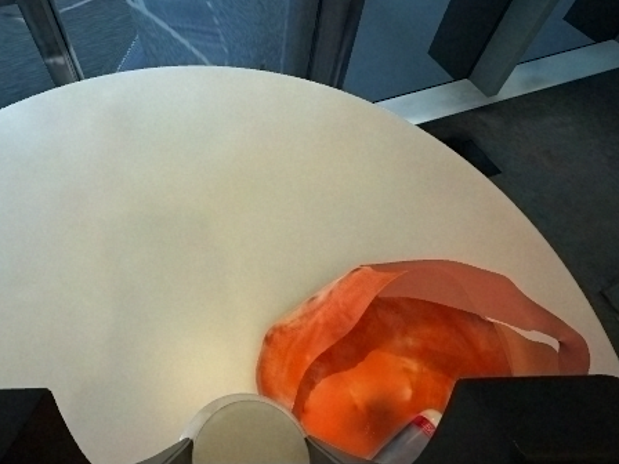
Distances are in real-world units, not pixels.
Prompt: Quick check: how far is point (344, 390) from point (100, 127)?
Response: 18.8in

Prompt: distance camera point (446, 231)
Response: 20.6in

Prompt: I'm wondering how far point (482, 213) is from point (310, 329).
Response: 11.3in

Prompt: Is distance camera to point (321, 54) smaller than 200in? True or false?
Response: true

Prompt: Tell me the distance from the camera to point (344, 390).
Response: 15.8in

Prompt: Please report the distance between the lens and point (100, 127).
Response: 21.6in

